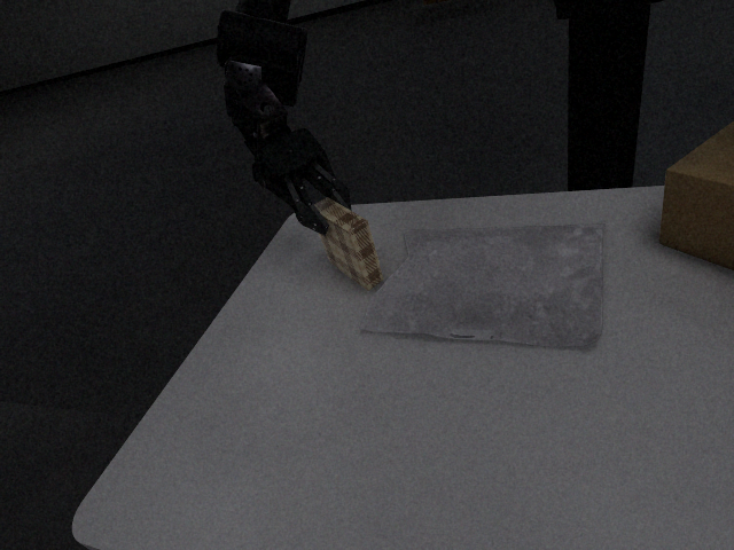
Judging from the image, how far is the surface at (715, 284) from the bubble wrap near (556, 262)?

approximately 6.4 inches

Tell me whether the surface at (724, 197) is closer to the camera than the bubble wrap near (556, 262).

yes

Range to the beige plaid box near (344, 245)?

approximately 24.1 inches

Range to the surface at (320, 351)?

approximately 22.7 inches

